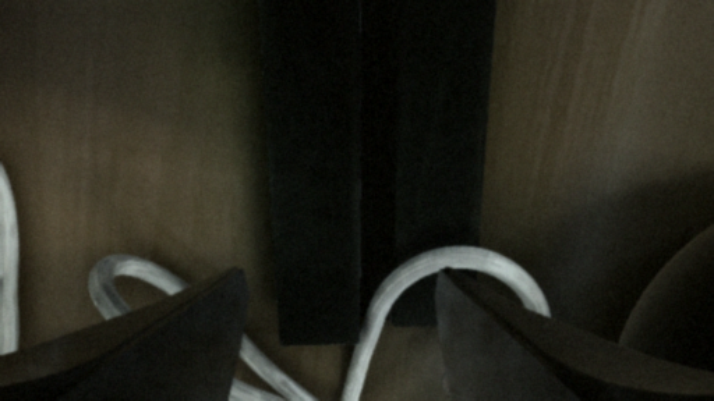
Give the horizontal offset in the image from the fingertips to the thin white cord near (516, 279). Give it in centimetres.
4.7 centimetres right
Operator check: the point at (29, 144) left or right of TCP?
Left
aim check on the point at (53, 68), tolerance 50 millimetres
No
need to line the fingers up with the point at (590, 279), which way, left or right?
Right
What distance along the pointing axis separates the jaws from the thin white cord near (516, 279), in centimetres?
Approximately 1.1 centimetres
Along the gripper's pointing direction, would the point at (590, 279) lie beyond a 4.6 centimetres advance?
No
